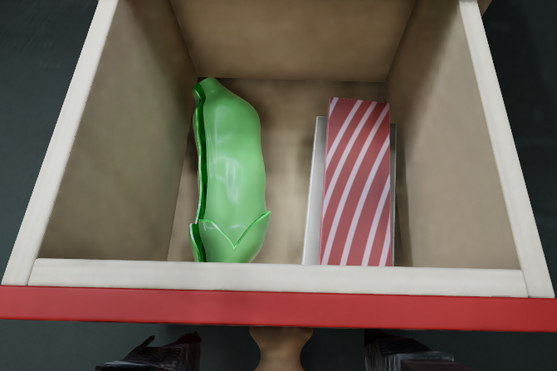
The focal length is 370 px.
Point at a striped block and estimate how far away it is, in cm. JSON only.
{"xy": [366, 146], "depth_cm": 14.5}
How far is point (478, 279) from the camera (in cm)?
7.6
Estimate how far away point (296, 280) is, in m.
0.075
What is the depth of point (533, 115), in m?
0.209
